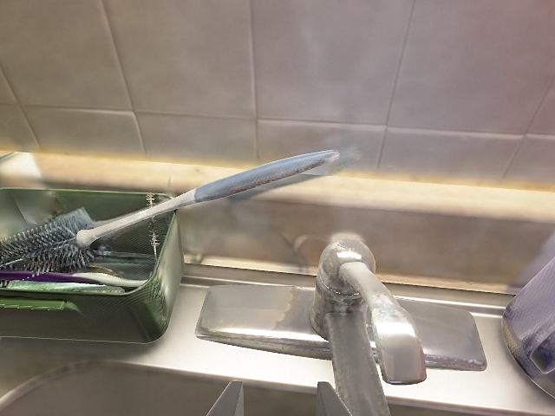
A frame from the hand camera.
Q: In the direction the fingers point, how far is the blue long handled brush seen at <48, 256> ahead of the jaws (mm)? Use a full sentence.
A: In the pointing direction, the distance still to close between the jaws and the blue long handled brush seen at <48, 256> is 226 mm.
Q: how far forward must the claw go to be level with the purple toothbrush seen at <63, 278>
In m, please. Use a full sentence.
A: In the gripper's forward direction, the gap from the tips to the purple toothbrush seen at <63, 278> measures 0.210 m.
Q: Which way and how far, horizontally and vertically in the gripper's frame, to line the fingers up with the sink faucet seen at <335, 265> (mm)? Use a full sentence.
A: In the gripper's frame, pointing the fingers straight at the sink faucet seen at <335, 265> calls for a shift of 37 mm right and 44 mm down.
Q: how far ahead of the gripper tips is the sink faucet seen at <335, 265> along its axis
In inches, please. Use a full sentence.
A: Counting only the direction the gripper points, the sink faucet seen at <335, 265> is ahead of the jaw tips by 6.2 in.
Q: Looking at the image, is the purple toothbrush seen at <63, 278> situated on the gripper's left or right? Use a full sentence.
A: In the photo, the purple toothbrush seen at <63, 278> is found to the left of the gripper.
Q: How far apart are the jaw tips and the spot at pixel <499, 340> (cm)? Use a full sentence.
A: The spot at pixel <499, 340> is located 30.4 cm from the end effector's fingertips.
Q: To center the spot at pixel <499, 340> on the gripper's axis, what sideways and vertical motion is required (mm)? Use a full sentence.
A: To line the gripper up with the spot at pixel <499, 340> in its own frame, it should move 189 mm right and 136 mm down.
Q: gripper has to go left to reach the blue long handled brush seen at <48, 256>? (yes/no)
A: Yes
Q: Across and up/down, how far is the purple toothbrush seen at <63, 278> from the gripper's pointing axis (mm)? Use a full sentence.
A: The in-plane displacement from the gripper axis to the purple toothbrush seen at <63, 278> amounts to 191 mm left and 87 mm down.
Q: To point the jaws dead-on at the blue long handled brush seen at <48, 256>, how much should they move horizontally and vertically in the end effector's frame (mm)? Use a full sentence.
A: The sideways and vertical offset from the gripper's axis to the blue long handled brush seen at <48, 256> is 211 mm left and 74 mm down.
